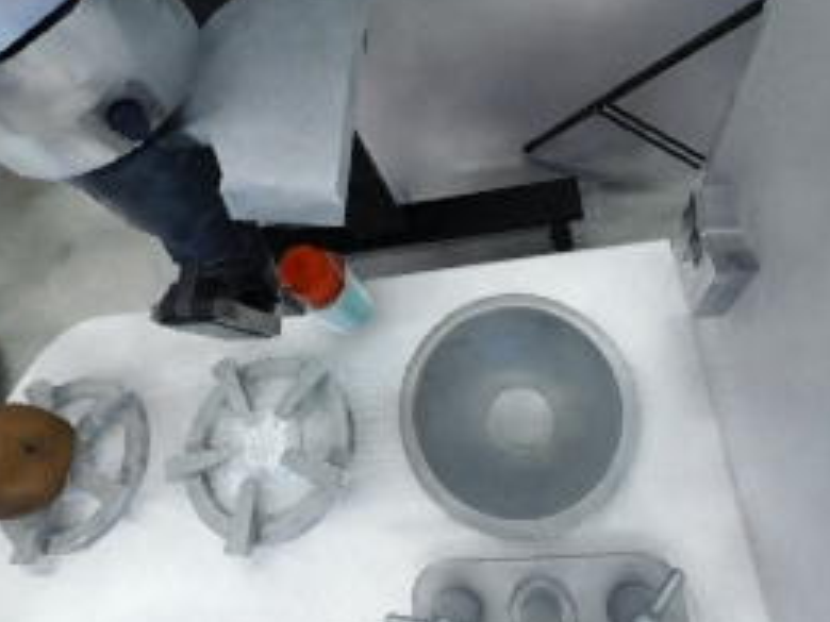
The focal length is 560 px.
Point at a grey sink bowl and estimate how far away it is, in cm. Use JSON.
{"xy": [566, 429], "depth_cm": 42.5}
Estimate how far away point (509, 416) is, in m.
0.442
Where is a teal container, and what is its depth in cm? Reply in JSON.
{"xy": [355, 301], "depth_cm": 40.4}
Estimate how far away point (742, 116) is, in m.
0.248
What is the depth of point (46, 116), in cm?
16.5
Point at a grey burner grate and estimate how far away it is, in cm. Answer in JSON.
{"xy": [100, 457], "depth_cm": 43.5}
